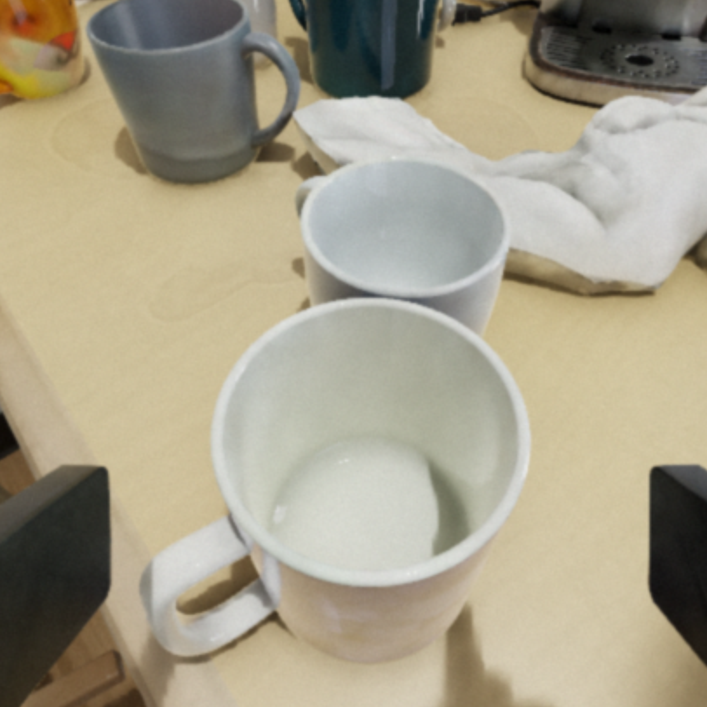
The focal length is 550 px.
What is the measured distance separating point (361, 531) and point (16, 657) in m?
0.149

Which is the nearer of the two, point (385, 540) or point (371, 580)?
point (371, 580)

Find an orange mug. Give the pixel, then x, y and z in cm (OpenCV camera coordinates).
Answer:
(33, 39), at (-22.2, -21.9, 36.8)

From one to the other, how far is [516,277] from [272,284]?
0.427 ft

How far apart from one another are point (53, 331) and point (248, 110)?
0.168 meters

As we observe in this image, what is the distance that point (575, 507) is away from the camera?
219mm

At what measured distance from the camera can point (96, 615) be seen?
0.933 m

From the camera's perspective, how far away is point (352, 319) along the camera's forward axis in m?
0.166

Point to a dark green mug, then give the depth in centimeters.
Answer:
(387, 53), 36.8 centimeters

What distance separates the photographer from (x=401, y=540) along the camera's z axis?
0.207 metres

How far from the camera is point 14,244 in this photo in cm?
31.3

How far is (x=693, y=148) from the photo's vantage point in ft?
0.826

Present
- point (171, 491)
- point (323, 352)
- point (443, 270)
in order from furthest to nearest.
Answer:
point (443, 270) > point (171, 491) > point (323, 352)

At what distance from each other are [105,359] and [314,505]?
12.6 centimetres

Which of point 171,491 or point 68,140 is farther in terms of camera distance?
point 68,140

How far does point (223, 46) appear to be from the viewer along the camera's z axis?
0.927 ft

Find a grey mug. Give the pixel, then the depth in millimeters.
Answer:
(188, 131), 309 millimeters

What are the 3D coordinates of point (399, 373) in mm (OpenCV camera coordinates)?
(15, 6, 187)

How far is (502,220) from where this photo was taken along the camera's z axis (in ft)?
0.645

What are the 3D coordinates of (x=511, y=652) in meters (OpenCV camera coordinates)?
(0.052, 0.097, 0.192)
